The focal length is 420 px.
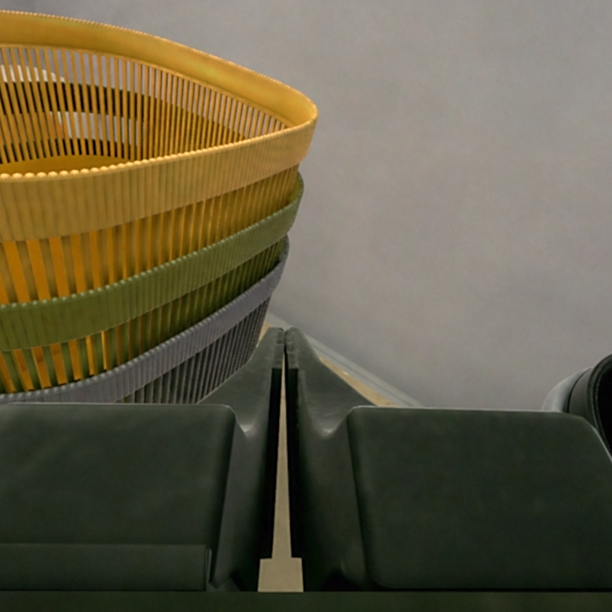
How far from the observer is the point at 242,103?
290 millimetres

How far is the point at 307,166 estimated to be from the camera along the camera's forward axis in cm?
54.6

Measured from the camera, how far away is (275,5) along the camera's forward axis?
0.47 m

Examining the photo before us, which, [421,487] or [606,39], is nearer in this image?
[421,487]

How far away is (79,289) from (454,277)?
1.382 feet

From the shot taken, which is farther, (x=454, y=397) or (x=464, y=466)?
(x=454, y=397)

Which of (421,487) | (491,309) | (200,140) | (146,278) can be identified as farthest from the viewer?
(491,309)

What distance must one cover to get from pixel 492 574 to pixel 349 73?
20.47 inches

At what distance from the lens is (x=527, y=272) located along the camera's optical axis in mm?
462

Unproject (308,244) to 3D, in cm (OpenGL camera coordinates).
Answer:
(0.4, 9.1, -60.4)

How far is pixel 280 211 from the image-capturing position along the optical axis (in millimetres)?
225

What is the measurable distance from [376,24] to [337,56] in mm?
53

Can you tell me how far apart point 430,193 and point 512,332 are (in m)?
0.19

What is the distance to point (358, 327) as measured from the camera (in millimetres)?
624

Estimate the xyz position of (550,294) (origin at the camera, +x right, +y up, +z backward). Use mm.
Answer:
(266, 14, -460)

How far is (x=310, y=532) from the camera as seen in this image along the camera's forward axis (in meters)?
0.07

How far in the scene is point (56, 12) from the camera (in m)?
0.67
